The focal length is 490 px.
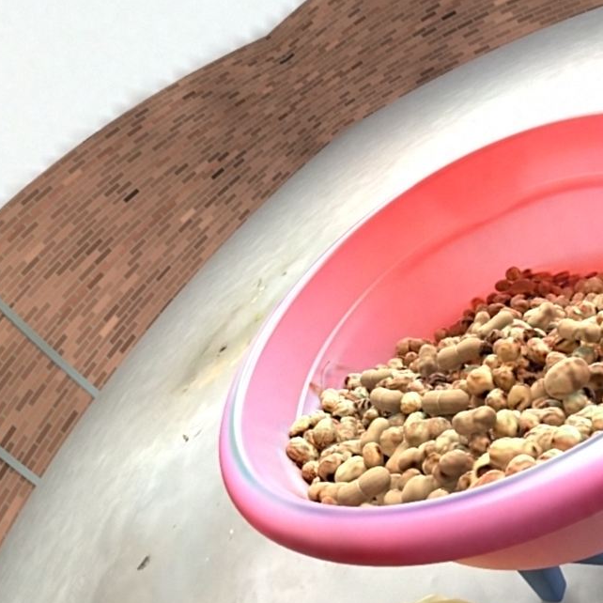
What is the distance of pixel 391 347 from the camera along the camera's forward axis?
0.457 meters

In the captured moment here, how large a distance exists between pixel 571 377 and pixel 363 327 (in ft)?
0.852

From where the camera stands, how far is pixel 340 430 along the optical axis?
313mm

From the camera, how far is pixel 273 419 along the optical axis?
34.4 cm

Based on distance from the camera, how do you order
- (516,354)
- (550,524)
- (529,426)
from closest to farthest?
(550,524) → (529,426) → (516,354)

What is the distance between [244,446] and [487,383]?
0.148 metres

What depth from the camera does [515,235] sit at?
17.21 inches

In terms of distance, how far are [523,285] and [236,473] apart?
316mm

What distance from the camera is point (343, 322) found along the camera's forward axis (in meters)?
0.446

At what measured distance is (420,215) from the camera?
46.3 cm

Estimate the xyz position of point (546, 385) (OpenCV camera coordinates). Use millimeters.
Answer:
(118, 37, 211)

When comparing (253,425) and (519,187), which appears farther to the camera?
(519,187)

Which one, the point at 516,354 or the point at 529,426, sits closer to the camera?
the point at 529,426

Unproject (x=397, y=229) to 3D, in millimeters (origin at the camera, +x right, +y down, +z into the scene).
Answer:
(91, -71, 466)

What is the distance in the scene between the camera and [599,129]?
328 mm

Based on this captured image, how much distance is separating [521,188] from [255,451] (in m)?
0.333

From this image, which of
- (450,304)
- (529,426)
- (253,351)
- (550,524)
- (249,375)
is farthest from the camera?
(450,304)

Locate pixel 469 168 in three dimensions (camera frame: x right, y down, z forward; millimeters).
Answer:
(152, -132, 435)

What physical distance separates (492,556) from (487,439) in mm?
59

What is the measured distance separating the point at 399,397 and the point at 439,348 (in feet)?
0.398

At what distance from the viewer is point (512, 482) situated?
130 millimetres

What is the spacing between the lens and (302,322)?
0.429m

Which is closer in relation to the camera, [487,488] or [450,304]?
[487,488]
